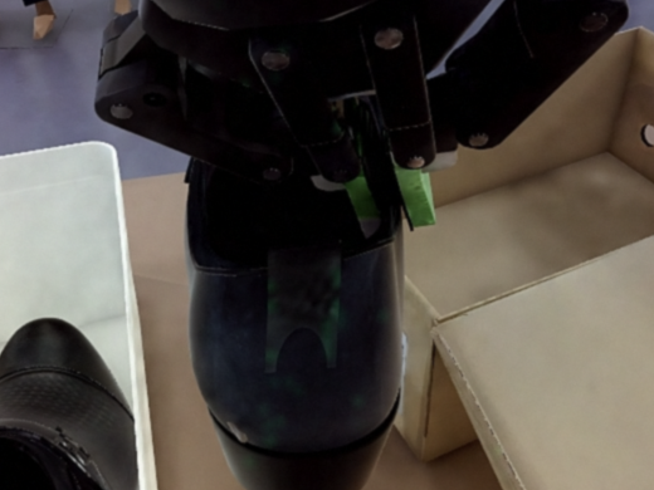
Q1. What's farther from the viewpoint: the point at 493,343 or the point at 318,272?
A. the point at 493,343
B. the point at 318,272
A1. A

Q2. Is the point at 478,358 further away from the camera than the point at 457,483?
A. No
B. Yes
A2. A

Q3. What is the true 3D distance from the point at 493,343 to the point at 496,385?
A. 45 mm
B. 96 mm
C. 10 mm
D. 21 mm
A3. D

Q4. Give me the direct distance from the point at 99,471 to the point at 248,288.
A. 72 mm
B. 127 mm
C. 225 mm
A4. C

